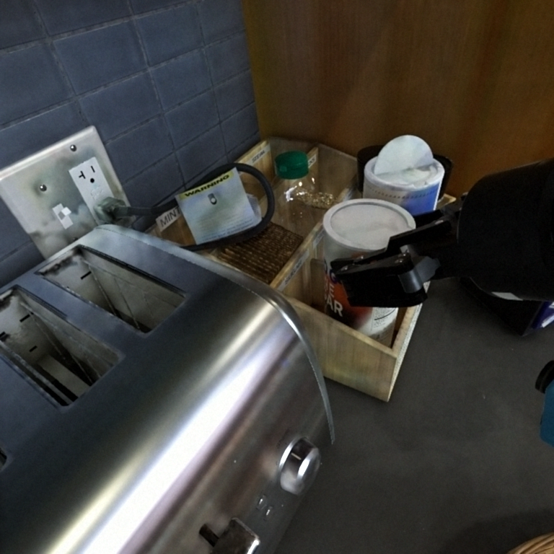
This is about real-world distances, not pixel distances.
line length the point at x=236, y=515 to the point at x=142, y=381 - 0.10 m
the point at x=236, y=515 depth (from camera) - 0.21 m
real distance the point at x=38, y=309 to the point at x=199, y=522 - 0.19 m
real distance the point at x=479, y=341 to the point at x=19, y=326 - 0.47 m
